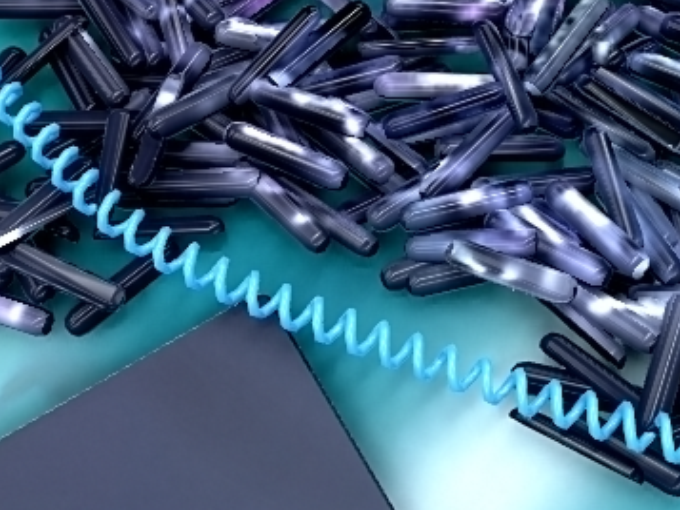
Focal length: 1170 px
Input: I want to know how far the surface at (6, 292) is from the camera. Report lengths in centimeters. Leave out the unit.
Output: 25.7
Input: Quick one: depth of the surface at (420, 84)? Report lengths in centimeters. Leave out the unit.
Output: 24.8
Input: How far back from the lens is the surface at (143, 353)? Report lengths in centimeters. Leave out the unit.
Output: 24.8
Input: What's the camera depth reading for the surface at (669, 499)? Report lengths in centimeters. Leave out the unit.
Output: 22.3
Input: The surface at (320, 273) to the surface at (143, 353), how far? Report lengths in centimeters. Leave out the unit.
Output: 4.0
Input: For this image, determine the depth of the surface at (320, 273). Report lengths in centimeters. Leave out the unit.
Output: 24.9
